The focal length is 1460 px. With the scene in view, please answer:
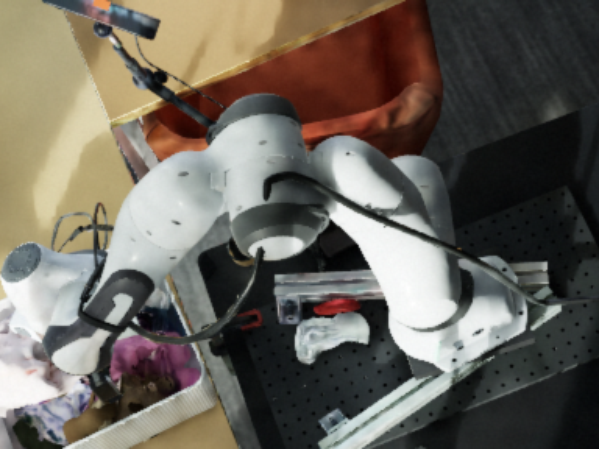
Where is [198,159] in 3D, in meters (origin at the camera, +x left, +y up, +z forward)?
(0.126, 0.081, 1.826)

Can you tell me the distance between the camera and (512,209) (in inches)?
98.62

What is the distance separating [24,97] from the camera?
2767mm

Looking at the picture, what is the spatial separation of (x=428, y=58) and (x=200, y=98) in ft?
1.757

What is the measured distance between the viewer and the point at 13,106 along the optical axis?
276.3 cm

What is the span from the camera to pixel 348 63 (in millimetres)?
3046

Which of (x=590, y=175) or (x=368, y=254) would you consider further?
(x=590, y=175)

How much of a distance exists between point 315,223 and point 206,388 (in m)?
0.661

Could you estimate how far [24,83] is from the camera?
9.120 ft

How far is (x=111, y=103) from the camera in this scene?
107.59 inches

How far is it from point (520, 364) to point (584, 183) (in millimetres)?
349

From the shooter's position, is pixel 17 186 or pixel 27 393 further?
pixel 17 186

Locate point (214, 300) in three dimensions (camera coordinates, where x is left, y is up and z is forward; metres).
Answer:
(0.148, -0.132, 2.528)

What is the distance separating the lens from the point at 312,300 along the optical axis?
247.8cm

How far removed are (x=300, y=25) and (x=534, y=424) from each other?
0.878 meters

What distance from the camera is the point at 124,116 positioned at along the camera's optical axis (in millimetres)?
2720

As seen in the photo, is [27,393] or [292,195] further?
[27,393]
